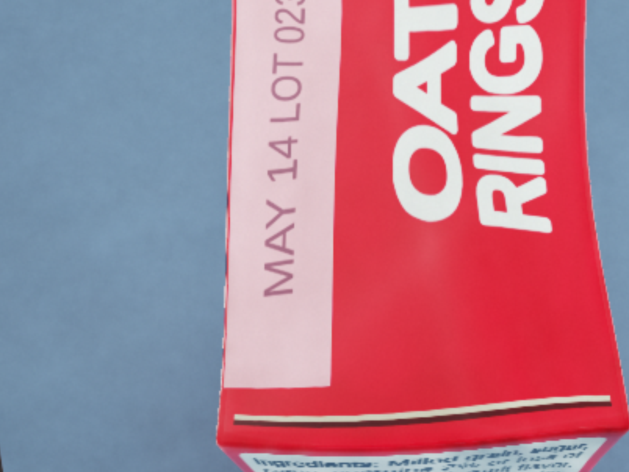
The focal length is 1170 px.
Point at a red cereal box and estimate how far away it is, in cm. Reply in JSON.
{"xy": [484, 408], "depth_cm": 10.7}
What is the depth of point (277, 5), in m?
0.12
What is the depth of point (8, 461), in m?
0.23
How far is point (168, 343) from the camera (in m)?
0.24
